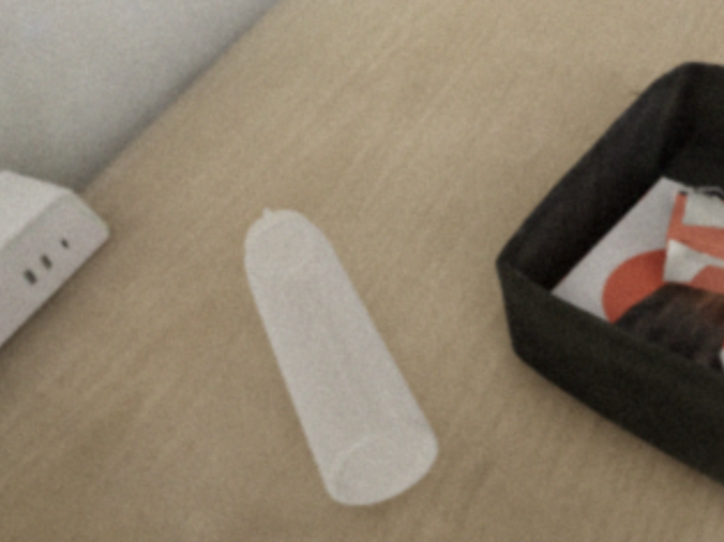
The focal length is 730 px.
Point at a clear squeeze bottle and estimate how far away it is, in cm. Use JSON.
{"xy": [365, 462], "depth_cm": 30.4}
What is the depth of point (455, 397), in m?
0.349
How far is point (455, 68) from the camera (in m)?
0.544
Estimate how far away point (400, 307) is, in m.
0.398
